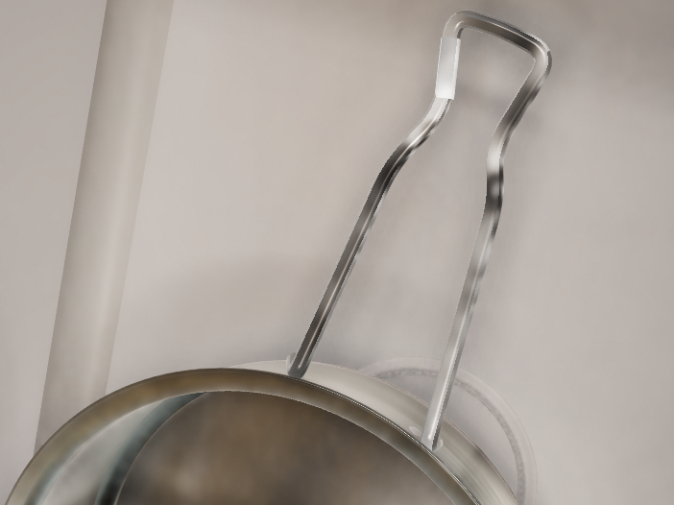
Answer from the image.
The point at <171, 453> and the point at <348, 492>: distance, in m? It comes to 0.034m.
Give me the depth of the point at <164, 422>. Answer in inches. I'd say 9.2in.
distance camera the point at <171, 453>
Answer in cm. About 23.4cm.
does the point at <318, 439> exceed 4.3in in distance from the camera yes
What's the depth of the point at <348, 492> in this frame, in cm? Estimated at 22.3cm.
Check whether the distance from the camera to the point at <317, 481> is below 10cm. no
